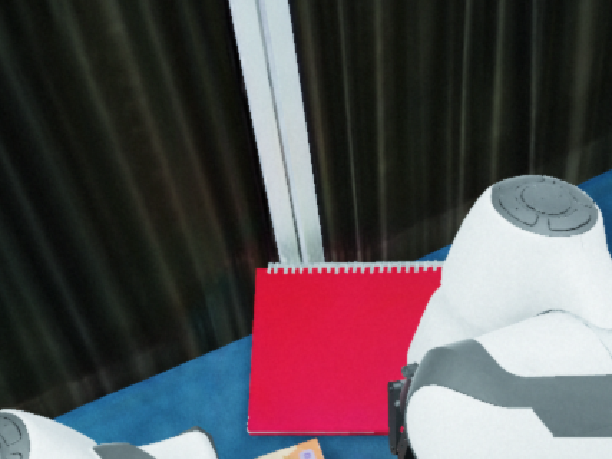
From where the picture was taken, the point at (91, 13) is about one hundred fifteen centimetres away.
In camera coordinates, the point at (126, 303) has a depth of one hundred forty-nine centimetres.
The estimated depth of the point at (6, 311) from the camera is one hundred forty centimetres.
